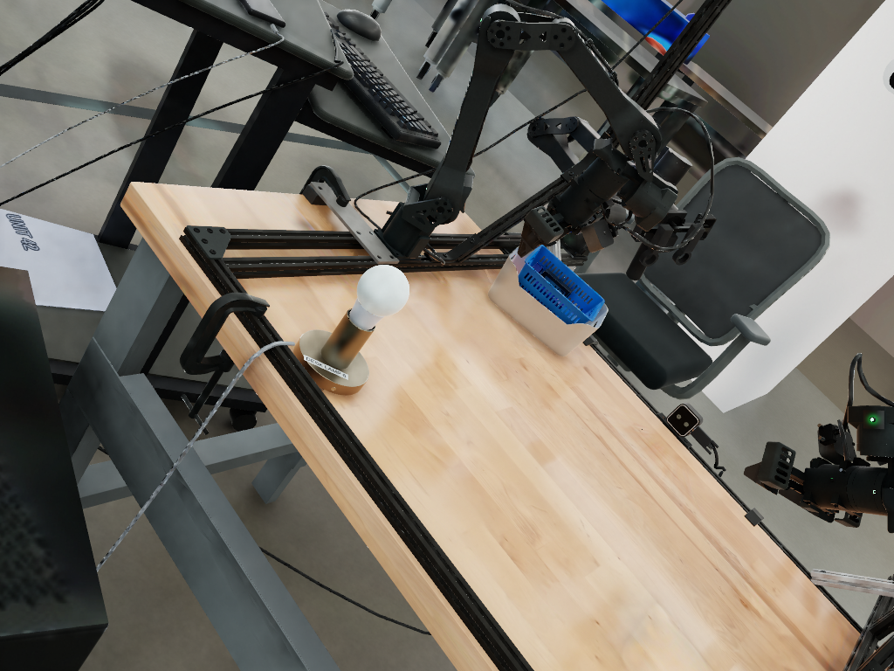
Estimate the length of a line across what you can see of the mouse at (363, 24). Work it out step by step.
Real size ≈ 11.3 cm
Edges: (338, 12), (381, 34)
Apparent size = sqrt((381 - 338)^2 + (34 - 12)^2) = 48 px
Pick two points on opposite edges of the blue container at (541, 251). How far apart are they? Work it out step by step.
Real size ≈ 15.3 cm
Edges: (524, 259), (593, 319)
Apparent size = sqrt((593 - 524)^2 + (319 - 259)^2) = 91 px
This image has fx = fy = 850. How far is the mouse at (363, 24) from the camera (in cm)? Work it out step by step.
Depth = focal length * real size / apparent size = 850 * 11.3 / 48 = 200.1 cm
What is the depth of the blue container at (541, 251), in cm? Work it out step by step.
Depth = focal length * real size / apparent size = 850 * 15.3 / 91 = 142.9 cm
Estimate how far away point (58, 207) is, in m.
2.355
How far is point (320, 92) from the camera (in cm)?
159.0
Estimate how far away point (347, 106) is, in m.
1.621
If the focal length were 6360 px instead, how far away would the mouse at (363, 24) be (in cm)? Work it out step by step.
Depth = focal length * real size / apparent size = 6360 * 11.3 / 48 = 1497.2 cm
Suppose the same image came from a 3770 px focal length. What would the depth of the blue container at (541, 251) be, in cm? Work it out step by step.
Depth = focal length * real size / apparent size = 3770 * 15.3 / 91 = 633.9 cm
